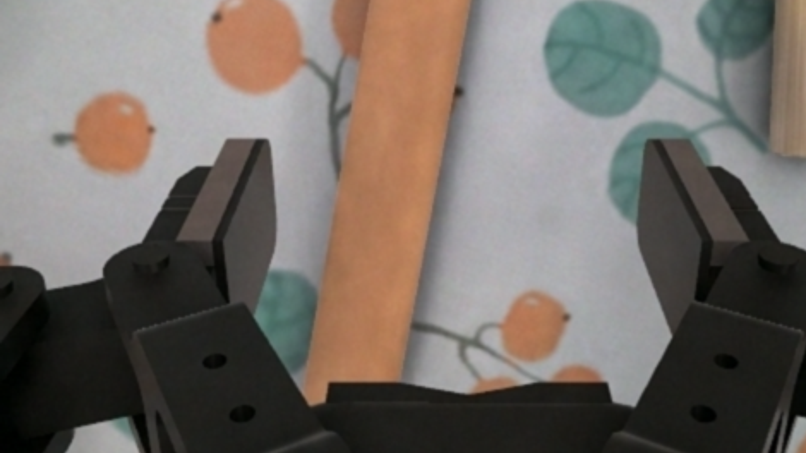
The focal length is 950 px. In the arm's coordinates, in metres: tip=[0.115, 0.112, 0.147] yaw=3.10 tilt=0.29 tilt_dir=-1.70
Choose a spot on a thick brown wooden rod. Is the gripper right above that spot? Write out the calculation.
Thick brown wooden rod: pixel (350, 342)
Where the gripper would land: (442, 123)
Gap right in the image ~ -0.026 m
Gap up in the image ~ -0.059 m
Image right, in the arm's axes = (cos(yaw), sin(yaw)) = (cos(3.10), sin(3.10)) = (-0.999, 0.042)
Image up, in the arm's axes = (-sin(yaw), cos(yaw)) = (-0.042, -0.999)
Move = gap right * image right + gap up * image up = -0.026 * (-0.999, 0.042) + (-0.059) * (-0.042, -0.999) = (0.028, 0.058) m
New position = tip + move = (0.115, 0.112) + (0.028, 0.058) = (0.143, 0.170) m
Length of the move = sqrt(0.028**2 + 0.058**2) = 0.064 m
Lined up (within 0.02 m)? 0.064 >= 0.02, so no
